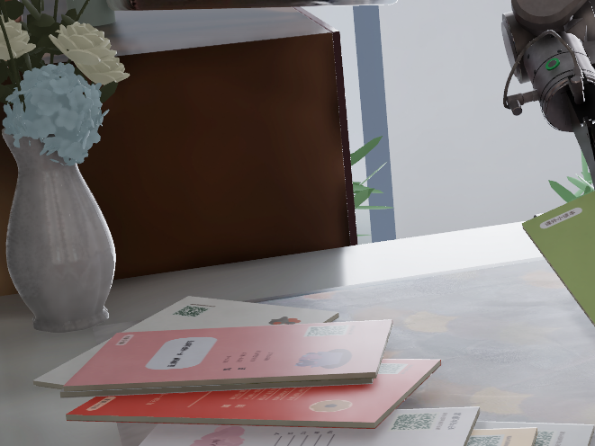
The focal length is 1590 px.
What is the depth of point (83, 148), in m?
1.363
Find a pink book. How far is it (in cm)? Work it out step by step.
Pixel: (155, 357)
Edge pixels: (86, 363), (385, 348)
Size in the image = √((385 − 86)² + (363 − 348)²) = 299 px
Physical size ≈ 23.9 cm
Distance from the camera = focal length × physical size ÷ size in the image = 1590 × 23.9 ÷ 299 = 127.1 cm
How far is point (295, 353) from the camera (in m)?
1.253
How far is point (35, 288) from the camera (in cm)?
139.3
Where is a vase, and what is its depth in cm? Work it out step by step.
Pixel: (66, 210)
Edge pixels: (7, 231), (108, 227)
Size in the image = √((108 − 7)² + (231 − 227)²) = 101 px
Physical size ≈ 8.7 cm
Distance from the camera = focal length × physical size ÷ size in the image = 1590 × 8.7 ÷ 101 = 137.0 cm
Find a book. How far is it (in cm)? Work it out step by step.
Pixel: (356, 382)
Edge pixels: (60, 393), (372, 383)
Size in the image = √((372 − 60)² + (393 − 383)²) = 312 px
Physical size ≈ 23.8 cm
Distance from the camera = focal length × physical size ÷ size in the image = 1590 × 23.8 ÷ 312 = 121.3 cm
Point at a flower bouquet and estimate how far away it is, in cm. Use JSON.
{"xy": [45, 107], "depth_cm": 134.4}
